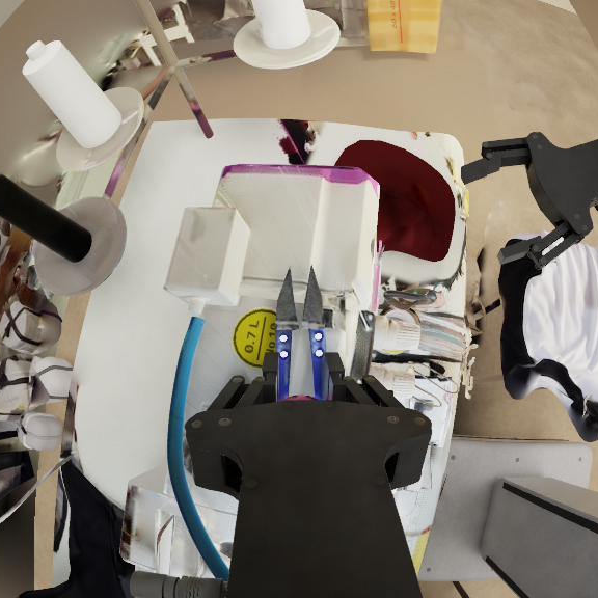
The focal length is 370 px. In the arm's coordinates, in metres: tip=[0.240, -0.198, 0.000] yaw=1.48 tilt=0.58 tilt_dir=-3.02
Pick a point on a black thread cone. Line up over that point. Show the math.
Black thread cone: at (49, 234)
Spot straight below the gripper: (303, 371)
Offset right in the picture ≈ -0.234 m
Offset up in the picture ≈ 0.118 m
Picture right, in the arm's axes = (cos(yaw), sin(yaw)) = (cos(1.48), sin(1.48)) = (0.091, 0.996)
Picture up, in the arm's axes = (-sin(yaw), cos(yaw)) = (-0.996, 0.091)
Move = offset right · picture right + offset up · picture up = -0.234 · (0.091, 0.996) + 0.118 · (-0.996, 0.091) = (-0.139, -0.222) m
Target = tip + move = (0.240, -0.198) + (-0.139, -0.222) = (0.101, -0.420) m
Distance to move = √((-0.139)² + (-0.222)²) = 0.262 m
Already lined up (within 0.02 m)? 0.262 ≥ 0.02, so no
